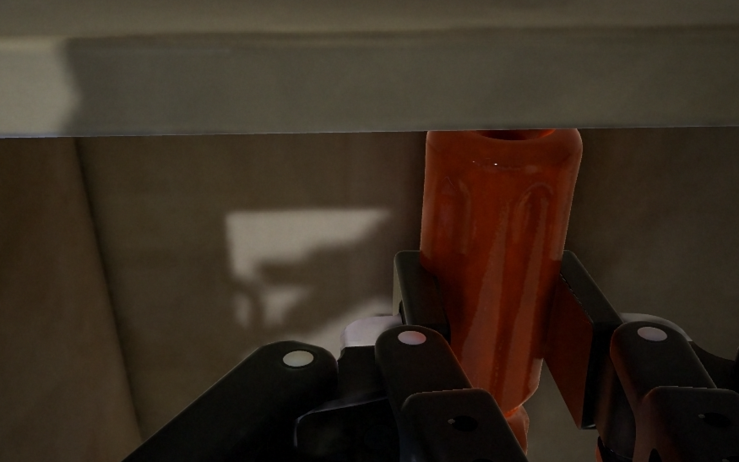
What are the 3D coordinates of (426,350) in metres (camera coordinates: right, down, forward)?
(0.009, 0.019, 0.121)

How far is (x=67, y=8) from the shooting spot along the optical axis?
6.6 centimetres

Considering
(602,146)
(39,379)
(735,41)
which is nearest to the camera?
(735,41)

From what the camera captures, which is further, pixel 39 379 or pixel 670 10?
pixel 39 379

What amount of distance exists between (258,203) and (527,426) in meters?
0.09

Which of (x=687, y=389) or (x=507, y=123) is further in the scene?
(x=687, y=389)

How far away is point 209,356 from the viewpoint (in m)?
0.19

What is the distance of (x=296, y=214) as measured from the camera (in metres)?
0.17

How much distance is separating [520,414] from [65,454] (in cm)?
10.0

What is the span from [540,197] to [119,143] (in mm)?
87

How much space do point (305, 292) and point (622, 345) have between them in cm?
8.2

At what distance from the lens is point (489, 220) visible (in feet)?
0.46

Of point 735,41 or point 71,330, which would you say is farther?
point 71,330

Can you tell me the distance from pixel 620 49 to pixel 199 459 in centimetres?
6.8

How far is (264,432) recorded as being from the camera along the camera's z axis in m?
0.10

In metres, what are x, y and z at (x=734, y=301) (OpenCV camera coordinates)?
(0.089, 0.017, 0.188)

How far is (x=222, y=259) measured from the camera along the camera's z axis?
178 millimetres

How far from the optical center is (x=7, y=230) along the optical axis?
129 mm

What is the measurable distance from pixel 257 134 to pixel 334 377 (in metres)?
0.07

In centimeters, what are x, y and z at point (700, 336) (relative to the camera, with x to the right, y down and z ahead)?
(8.3, 2.6, 19.3)

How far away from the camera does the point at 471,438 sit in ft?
0.31

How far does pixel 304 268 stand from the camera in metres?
0.18

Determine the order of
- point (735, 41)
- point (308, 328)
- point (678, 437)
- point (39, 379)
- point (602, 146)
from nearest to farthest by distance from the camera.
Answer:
1. point (735, 41)
2. point (678, 437)
3. point (39, 379)
4. point (602, 146)
5. point (308, 328)
